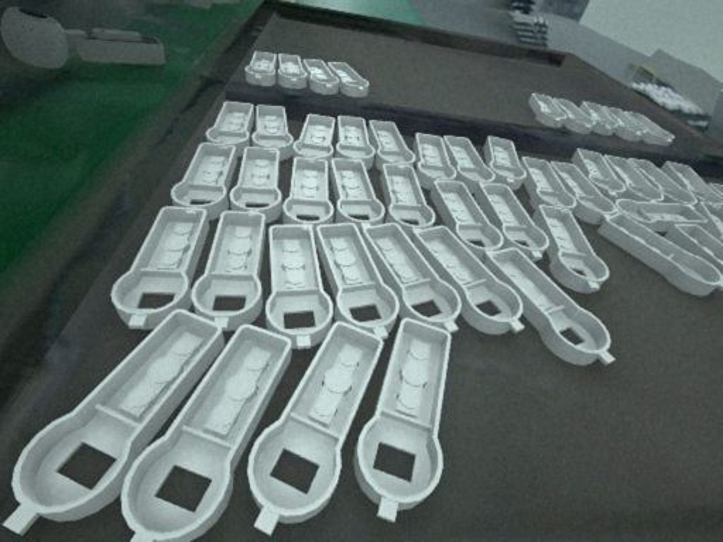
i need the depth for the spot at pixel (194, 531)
7.6 centimetres
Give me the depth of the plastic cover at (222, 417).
9.5 centimetres
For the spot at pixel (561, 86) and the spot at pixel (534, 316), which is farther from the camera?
the spot at pixel (561, 86)
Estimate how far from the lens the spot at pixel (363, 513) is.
8.8 centimetres
